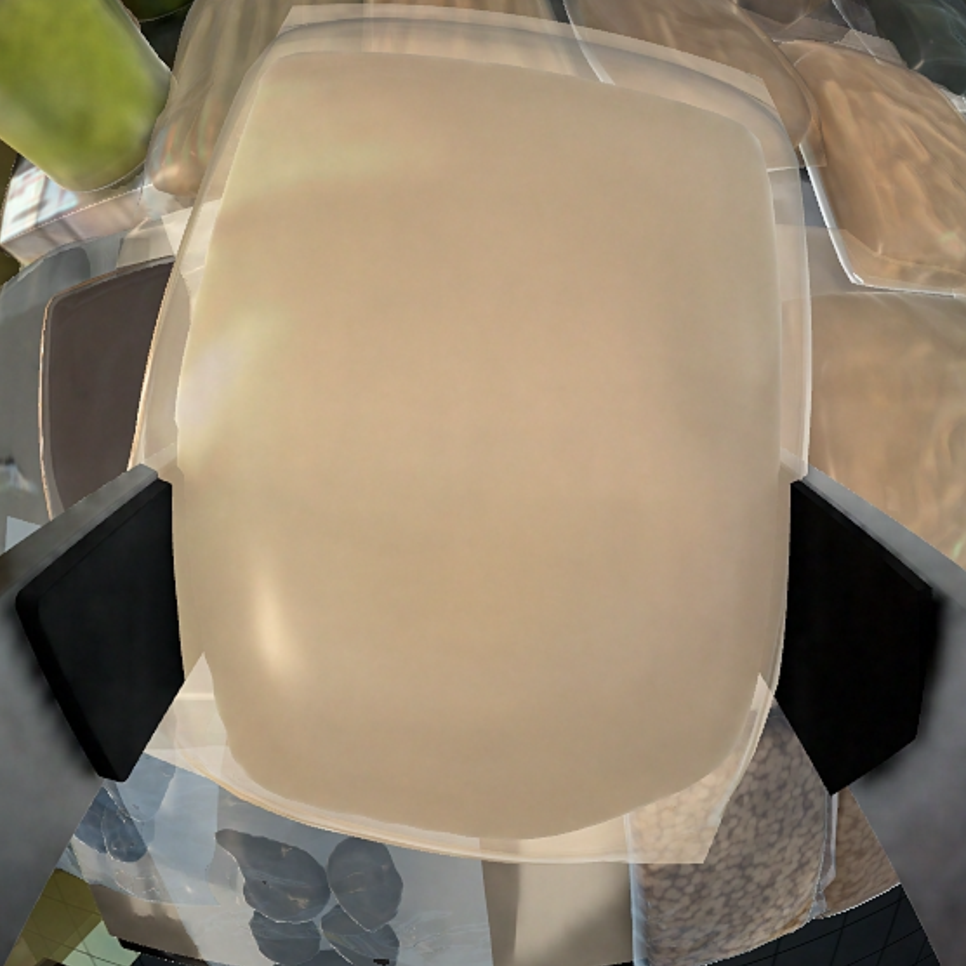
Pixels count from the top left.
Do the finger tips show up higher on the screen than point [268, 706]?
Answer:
yes
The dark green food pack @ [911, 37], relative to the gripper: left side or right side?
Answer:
right
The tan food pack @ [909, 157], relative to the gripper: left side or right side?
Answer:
right
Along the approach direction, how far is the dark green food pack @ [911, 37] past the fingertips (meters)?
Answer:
0.141 m
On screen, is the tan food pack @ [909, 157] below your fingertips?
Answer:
no
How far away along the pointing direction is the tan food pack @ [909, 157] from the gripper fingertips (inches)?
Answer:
4.1 in
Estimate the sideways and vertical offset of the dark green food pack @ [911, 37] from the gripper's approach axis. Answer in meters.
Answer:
0.208 m right and 0.176 m up
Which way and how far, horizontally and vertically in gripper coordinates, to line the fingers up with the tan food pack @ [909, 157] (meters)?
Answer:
0.165 m right and 0.096 m up
